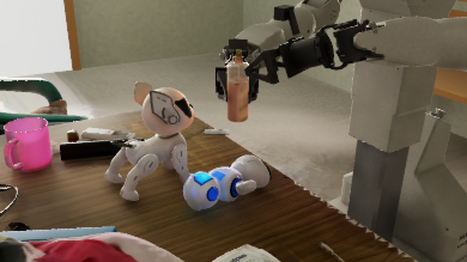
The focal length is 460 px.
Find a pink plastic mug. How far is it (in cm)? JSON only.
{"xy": [28, 150], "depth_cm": 94.6}
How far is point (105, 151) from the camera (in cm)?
103.1
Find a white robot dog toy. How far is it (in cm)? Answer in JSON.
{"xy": [167, 141], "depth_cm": 91.4}
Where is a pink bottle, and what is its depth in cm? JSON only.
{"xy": [238, 109], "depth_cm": 101.3}
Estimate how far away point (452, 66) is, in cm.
89.4
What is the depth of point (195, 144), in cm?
113.4
